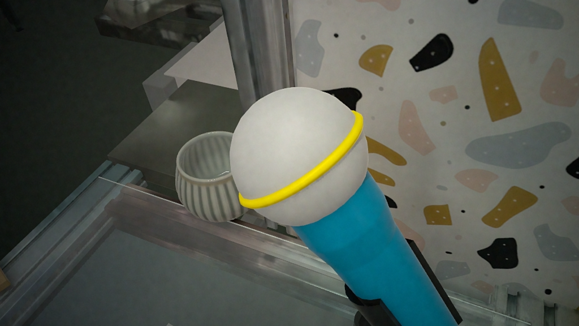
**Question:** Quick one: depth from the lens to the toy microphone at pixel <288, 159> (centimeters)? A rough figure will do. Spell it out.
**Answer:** Twelve centimetres

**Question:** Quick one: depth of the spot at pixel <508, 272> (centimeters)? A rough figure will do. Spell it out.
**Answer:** Thirty-six centimetres

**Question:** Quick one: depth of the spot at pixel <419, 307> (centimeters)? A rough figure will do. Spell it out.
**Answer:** Fifteen centimetres

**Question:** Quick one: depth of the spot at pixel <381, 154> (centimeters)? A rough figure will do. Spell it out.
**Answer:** Thirty-three centimetres

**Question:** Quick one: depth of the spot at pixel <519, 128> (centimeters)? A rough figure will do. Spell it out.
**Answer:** Twenty-seven centimetres

